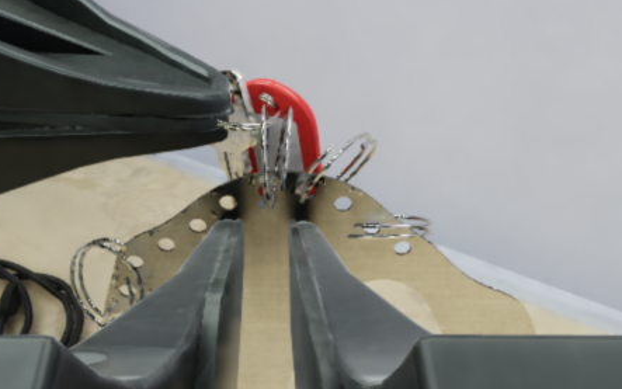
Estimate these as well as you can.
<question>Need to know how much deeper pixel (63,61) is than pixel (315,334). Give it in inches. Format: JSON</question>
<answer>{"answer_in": 2.3}</answer>
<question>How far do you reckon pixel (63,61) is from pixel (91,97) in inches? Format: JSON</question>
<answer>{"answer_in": 0.8}</answer>
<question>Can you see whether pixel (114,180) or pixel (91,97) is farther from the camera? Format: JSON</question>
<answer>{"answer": "pixel (114,180)"}</answer>
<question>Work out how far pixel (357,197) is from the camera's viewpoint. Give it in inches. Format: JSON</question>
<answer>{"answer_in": 6.0}</answer>
